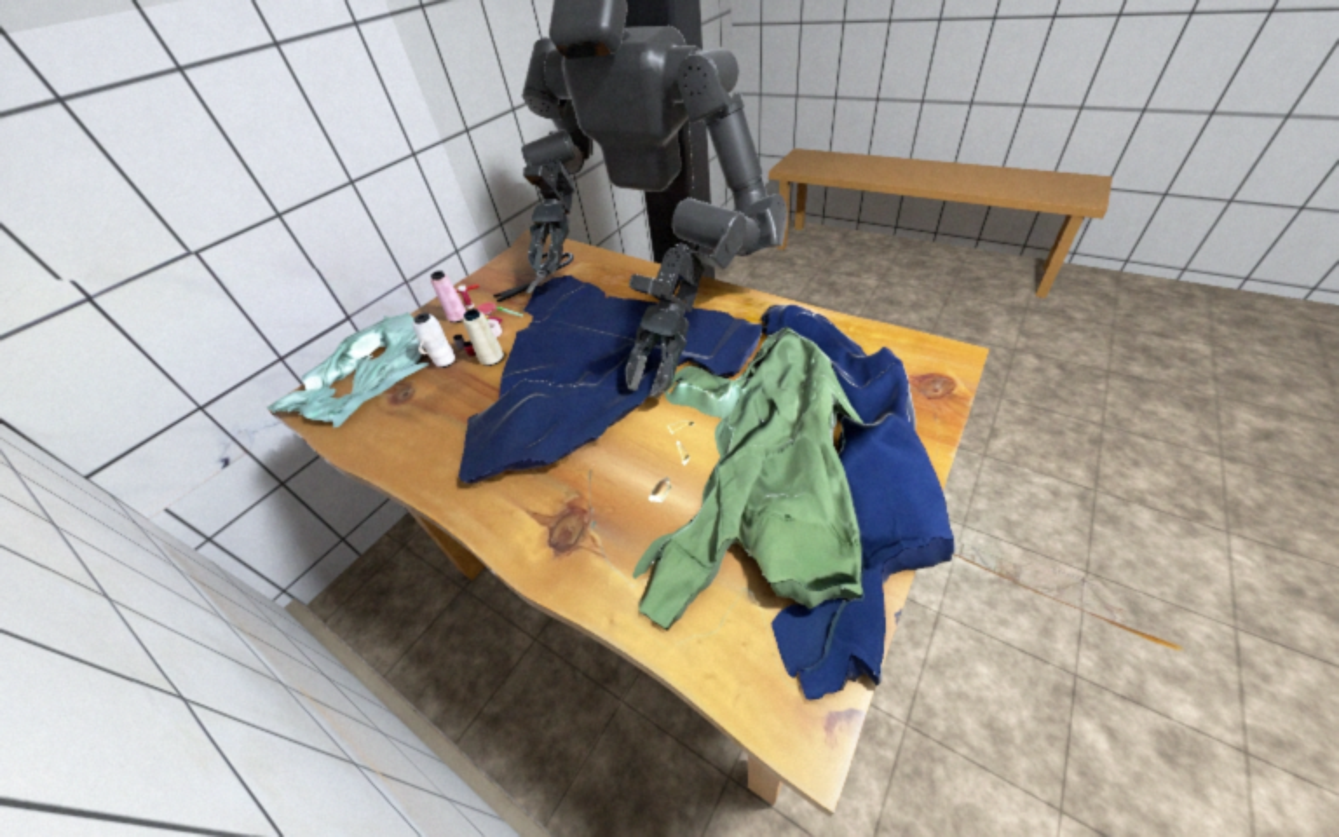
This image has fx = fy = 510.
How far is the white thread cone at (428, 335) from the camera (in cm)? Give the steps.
Actual size ≈ 12.9 cm
Opposite edges: (418, 315), (444, 367)
Size in the image = √((444 - 418)² + (367 - 315)²) = 58 px
Distance = focal length · actual size / size in the image = 510 · 12.9 / 58 = 113.4 cm
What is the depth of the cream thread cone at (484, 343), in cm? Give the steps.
Actual size ≈ 13.1 cm
Opposite edges: (468, 310), (495, 364)
Size in the image = √((495 - 468)² + (364 - 310)²) = 60 px
Distance = focal length · actual size / size in the image = 510 · 13.1 / 60 = 111.3 cm
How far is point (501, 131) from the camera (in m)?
1.785
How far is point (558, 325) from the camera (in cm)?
124.9
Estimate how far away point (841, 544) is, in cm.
74.2
